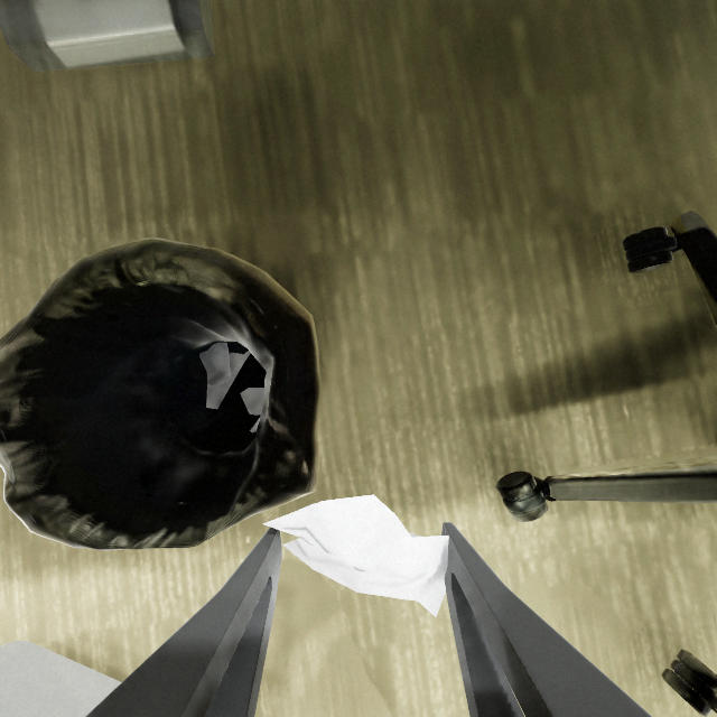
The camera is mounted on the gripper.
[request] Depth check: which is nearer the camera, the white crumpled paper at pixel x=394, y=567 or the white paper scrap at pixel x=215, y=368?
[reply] The white crumpled paper
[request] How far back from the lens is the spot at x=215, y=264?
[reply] 28.4 cm
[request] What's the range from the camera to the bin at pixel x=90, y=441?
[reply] 32.5 cm
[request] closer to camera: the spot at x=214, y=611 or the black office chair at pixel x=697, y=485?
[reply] The spot at x=214, y=611
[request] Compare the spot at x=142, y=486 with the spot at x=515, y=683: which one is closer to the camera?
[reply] The spot at x=515, y=683
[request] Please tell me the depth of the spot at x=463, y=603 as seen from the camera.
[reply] 10.7 cm
